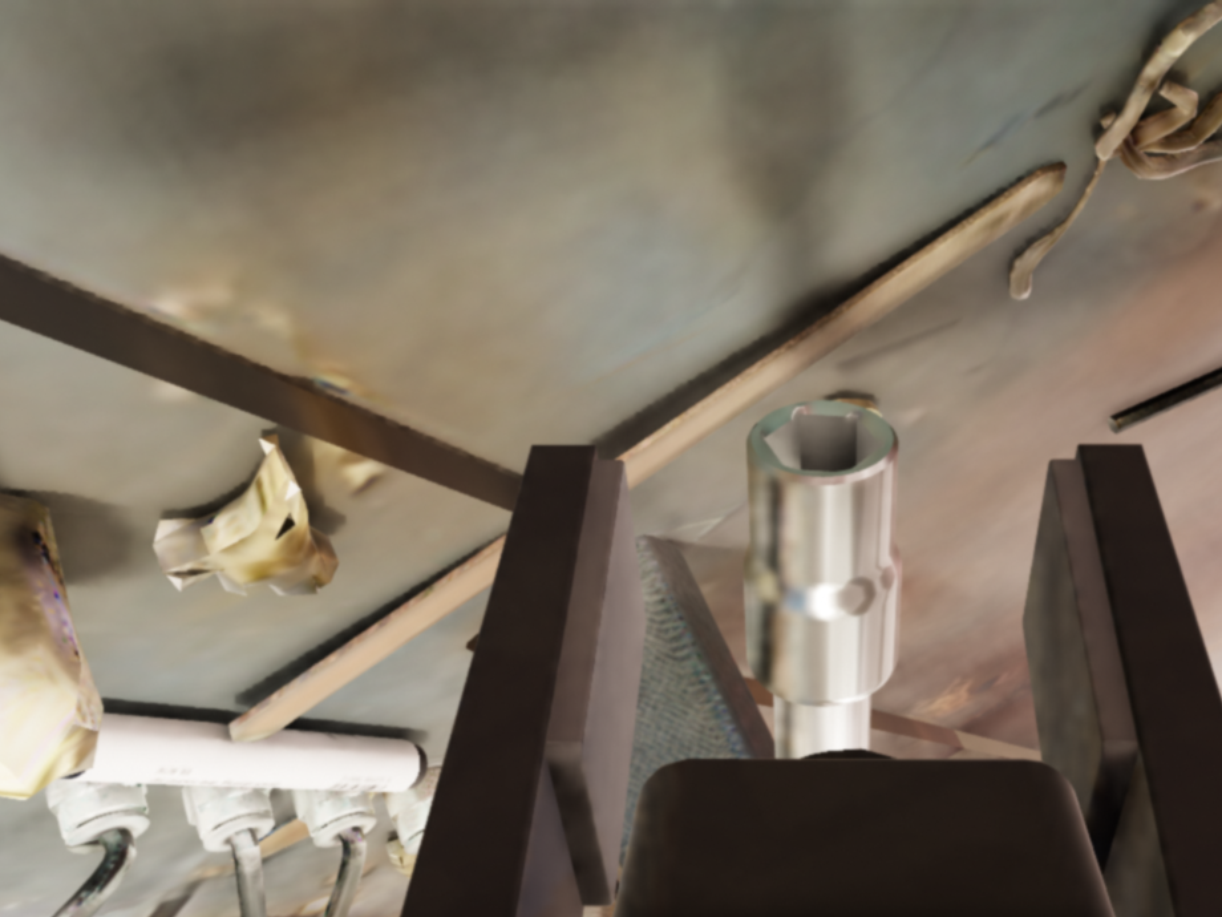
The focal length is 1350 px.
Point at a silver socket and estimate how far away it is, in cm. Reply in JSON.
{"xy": [816, 604], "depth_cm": 17.7}
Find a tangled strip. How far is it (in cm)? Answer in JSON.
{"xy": [1121, 126], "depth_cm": 30.2}
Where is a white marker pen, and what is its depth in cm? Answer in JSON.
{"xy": [312, 762], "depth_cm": 34.7}
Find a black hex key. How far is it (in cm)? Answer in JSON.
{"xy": [1209, 383], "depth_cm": 48.4}
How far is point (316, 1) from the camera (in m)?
0.191
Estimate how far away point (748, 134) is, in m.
0.259
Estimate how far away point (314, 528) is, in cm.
27.9
